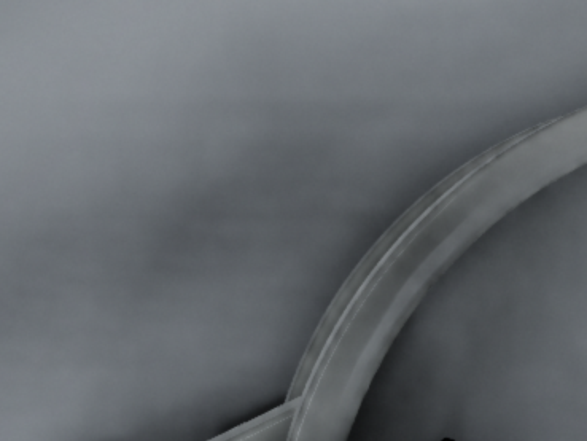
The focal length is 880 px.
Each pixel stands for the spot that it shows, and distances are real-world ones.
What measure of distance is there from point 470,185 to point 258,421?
3.8 cm

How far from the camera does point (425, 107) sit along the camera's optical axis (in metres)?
0.12

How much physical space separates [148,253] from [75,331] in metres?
0.01

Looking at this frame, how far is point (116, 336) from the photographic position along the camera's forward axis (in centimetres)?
11.7

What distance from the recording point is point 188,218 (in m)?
0.12

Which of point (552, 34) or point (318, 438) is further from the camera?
point (552, 34)

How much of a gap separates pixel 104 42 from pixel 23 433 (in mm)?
52

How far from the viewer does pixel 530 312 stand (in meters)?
0.12

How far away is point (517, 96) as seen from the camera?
0.12 m

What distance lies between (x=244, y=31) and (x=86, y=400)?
0.175ft

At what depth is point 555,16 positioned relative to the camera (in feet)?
0.39

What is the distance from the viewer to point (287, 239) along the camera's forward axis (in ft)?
0.39

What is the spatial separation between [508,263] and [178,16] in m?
0.06

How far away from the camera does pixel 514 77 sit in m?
0.12

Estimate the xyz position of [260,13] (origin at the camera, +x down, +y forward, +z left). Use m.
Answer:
(-0.028, 0.118, 0.005)

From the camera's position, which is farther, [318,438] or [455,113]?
[455,113]

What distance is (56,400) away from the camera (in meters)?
0.12

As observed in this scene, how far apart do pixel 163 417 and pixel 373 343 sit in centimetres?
3.5

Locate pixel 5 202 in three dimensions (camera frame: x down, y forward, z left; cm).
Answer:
(-0.2, 11.6, 3.8)

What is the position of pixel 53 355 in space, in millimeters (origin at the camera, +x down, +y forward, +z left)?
(18, 117, 31)
